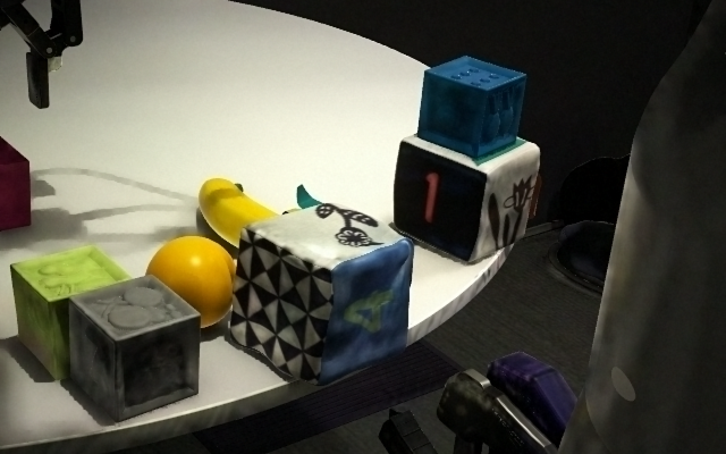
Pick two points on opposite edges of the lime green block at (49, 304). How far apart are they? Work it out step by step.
Actual size ≈ 7.0 cm
Opposite edges: (24, 345), (87, 246)
Size in pixels = √((87 - 24)² + (345 - 246)²) = 117 px
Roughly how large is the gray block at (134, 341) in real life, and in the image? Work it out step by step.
Actual size ≈ 7.6 cm
Opposite edges: (117, 282), (154, 409)
Size in pixels = √((154 - 117)² + (409 - 282)²) = 132 px
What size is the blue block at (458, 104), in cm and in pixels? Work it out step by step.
Actual size ≈ 7.7 cm
Opposite edges: (421, 98), (520, 115)
Size in pixels = √((520 - 421)² + (115 - 98)²) = 100 px
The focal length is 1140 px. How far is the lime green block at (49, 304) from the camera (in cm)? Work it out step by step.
Depth = focal length × actual size / size in pixels = 1140 × 7.0 / 117 = 68.2 cm
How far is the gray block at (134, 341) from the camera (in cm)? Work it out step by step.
Depth = focal length × actual size / size in pixels = 1140 × 7.6 / 132 = 65.6 cm
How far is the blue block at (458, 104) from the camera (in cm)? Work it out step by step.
Depth = focal length × actual size / size in pixels = 1140 × 7.7 / 100 = 87.8 cm
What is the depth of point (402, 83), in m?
1.206
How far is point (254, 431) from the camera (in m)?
1.864
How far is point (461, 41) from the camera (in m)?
2.228
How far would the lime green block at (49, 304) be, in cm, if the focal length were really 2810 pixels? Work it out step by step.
Depth = focal length × actual size / size in pixels = 2810 × 7.0 / 117 = 168.1 cm
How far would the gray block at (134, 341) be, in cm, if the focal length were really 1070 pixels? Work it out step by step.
Depth = focal length × actual size / size in pixels = 1070 × 7.6 / 132 = 61.6 cm
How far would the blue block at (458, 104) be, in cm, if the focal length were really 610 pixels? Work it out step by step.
Depth = focal length × actual size / size in pixels = 610 × 7.7 / 100 = 47.0 cm
